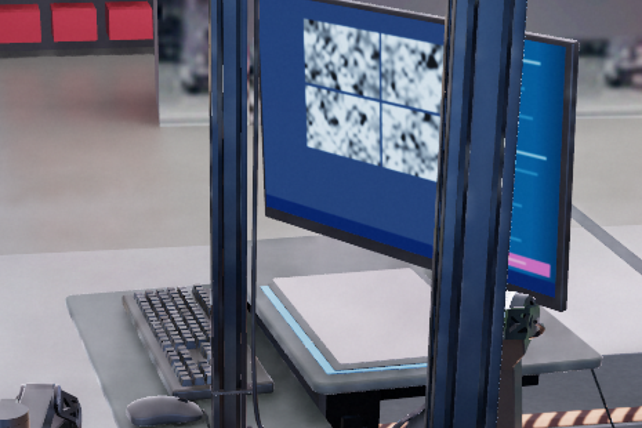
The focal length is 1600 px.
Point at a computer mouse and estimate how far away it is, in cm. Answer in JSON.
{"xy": [182, 410], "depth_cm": 234.8}
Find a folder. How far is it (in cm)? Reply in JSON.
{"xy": [298, 327], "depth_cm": 251.6}
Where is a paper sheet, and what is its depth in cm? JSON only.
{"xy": [363, 314], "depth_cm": 256.5}
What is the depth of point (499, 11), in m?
0.856
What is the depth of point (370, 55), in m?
2.322
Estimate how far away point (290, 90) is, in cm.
247.6
